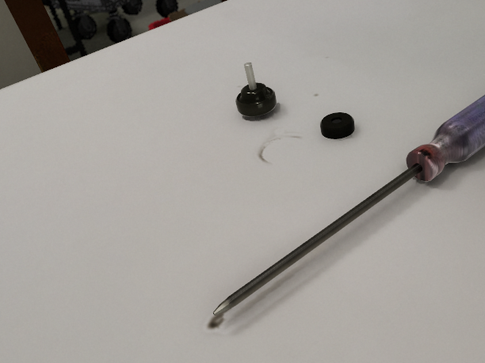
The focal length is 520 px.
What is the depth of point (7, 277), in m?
0.27
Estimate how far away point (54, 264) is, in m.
0.27
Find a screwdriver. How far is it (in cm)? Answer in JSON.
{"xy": [452, 149], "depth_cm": 25.8}
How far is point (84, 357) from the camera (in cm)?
21.6
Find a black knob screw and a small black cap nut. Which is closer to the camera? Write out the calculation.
Black knob screw: at (265, 101), depth ≈ 34.0 cm
Small black cap nut: at (339, 125), depth ≈ 30.7 cm
Depths: 30.7 < 34.0
Closer to the camera: small black cap nut
